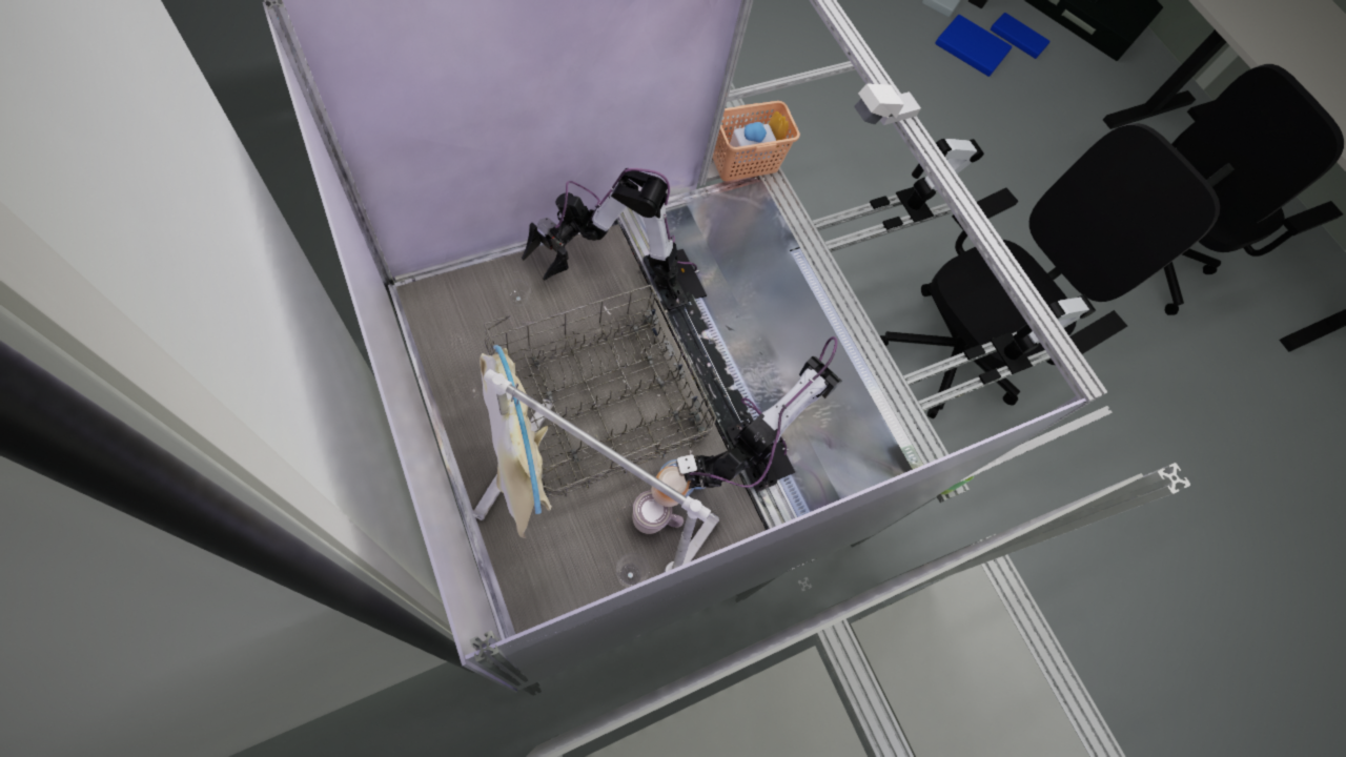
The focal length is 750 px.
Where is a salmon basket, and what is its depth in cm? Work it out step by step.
Pixel: (728, 166)
Opposite edges: (749, 104), (761, 175)
Size in the image = √((761 − 749)² + (175 − 104)²) = 72 px
Actual size ≈ 23.4 cm
Depth = focal length × actual size / size in the image = 750 × 23.4 / 72 = 243.8 cm
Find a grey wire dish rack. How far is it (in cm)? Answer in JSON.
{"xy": [695, 403], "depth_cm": 208.2}
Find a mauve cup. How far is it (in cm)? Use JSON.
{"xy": [648, 512], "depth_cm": 193.3}
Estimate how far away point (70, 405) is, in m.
0.430
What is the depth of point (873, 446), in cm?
218.5
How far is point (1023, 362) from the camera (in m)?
2.364
